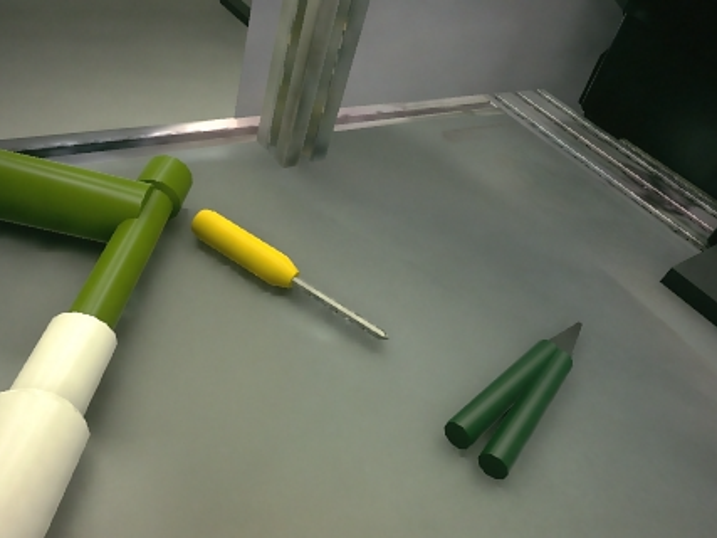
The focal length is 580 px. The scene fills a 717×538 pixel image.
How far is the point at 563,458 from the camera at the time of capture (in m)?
0.23

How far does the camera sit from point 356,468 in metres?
0.20

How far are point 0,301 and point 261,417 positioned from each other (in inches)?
4.13

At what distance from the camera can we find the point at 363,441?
8.24 inches

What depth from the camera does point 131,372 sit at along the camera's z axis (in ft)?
0.68

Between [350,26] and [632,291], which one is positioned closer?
[350,26]

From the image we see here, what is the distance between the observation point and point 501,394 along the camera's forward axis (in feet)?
0.74

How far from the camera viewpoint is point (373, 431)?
21.3 centimetres

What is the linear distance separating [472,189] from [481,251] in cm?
5.9

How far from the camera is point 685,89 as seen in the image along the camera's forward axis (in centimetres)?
44.4

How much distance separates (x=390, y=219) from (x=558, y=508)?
0.528 ft

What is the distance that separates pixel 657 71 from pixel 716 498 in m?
0.34

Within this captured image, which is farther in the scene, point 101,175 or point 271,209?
point 271,209

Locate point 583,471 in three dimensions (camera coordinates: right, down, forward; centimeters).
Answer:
(8.6, 7.7, 22.4)

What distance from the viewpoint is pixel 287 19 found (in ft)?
0.93

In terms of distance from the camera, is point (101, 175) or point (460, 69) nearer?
point (101, 175)

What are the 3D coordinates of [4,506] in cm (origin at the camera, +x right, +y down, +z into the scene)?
(-8.4, 5.7, 13.9)
